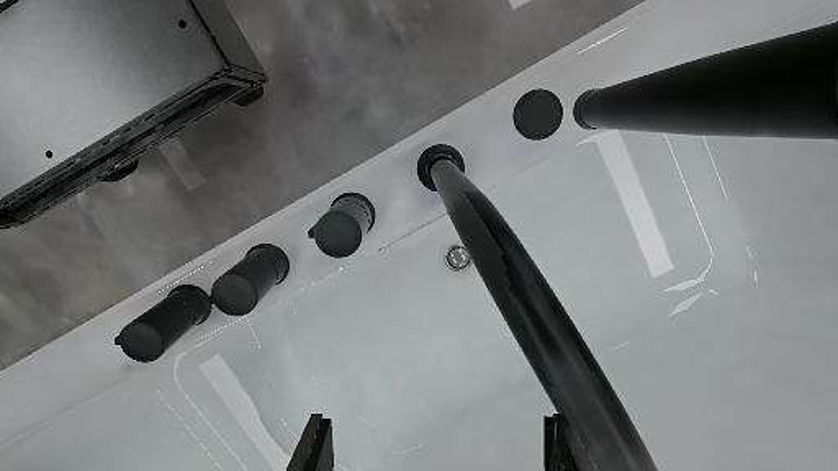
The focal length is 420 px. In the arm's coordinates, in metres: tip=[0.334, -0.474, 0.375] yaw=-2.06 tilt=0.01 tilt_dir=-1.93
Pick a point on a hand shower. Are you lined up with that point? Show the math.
Hand shower: pixel (732, 95)
Where the gripper would land: (423, 225)
Error right in the image ≈ 0.086 m
Error up in the image ≈ 0.109 m
Image right, in the arm's axes = (cos(yaw), sin(yaw)) = (cos(-2.06), sin(-2.06)) = (-0.470, -0.883)
Image up, in the arm's axes = (-sin(yaw), cos(yaw)) = (0.883, -0.470)
Move = error right × image right + error up × image up = 0.086 × (-0.470, -0.883) + 0.109 × (0.883, -0.470) = (0.056, -0.127) m
Goal = tip + move = (0.334, -0.474) + (0.056, -0.127) = (0.390, -0.601) m
Length of the move = √(0.056² + (-0.127)²) = 0.139 m
Lined up (within 0.02 m)? 0.139 ≥ 0.02, so no
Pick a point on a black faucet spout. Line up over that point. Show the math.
Black faucet spout: pixel (601, 419)
Where the gripper would land: (423, 225)
Error right in the image ≈ 0.059 m
Error up in the image ≈ 0.000 m
Image right, in the arm's axes = (cos(yaw), sin(yaw)) = (cos(-2.06), sin(-2.06)) = (-0.470, -0.883)
Image up, in the arm's axes = (-sin(yaw), cos(yaw)) = (0.883, -0.470)
Move = error right × image right + error up × image up = 0.059 × (-0.470, -0.883) + 0.000 × (0.883, -0.470) = (-0.028, -0.052) m
Goal = tip + move = (0.334, -0.474) + (-0.028, -0.052) = (0.306, -0.526) m
Length of the move = √((-0.028)² + (-0.052)²) = 0.059 m
Lined up to begin with (within 0.02 m)? 0.059 ≥ 0.02, so no
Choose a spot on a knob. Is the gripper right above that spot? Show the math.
Knob: pixel (346, 213)
Where the gripper would land: (423, 225)
Error right in the image ≈ -0.063 m
Error up in the image ≈ 0.033 m
Image right, in the arm's axes = (cos(yaw), sin(yaw)) = (cos(-2.06), sin(-2.06)) = (-0.470, -0.883)
Image up, in the arm's axes = (-sin(yaw), cos(yaw)) = (0.883, -0.470)
Move = error right × image right + error up × image up = -0.063 × (-0.470, -0.883) + 0.033 × (0.883, -0.470) = (0.059, 0.040) m
Goal = tip + move = (0.334, -0.474) + (0.059, 0.040) = (0.393, -0.434) m
Length of the move = √(0.059² + 0.040²) = 0.071 m
Lined up (within 0.02 m)? 0.071 ≥ 0.02, so no
